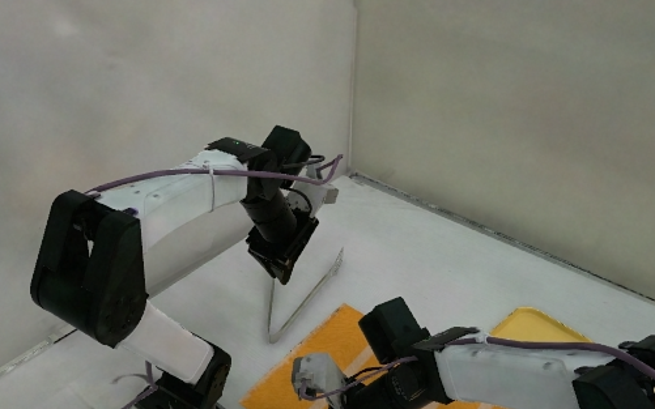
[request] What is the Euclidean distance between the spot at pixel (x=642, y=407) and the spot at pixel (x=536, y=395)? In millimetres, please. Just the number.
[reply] 94
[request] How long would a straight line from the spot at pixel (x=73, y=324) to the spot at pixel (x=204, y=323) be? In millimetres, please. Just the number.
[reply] 480
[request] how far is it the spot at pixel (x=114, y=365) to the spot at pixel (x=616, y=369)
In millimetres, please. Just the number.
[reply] 757
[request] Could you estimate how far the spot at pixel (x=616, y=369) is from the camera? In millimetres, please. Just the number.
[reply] 375
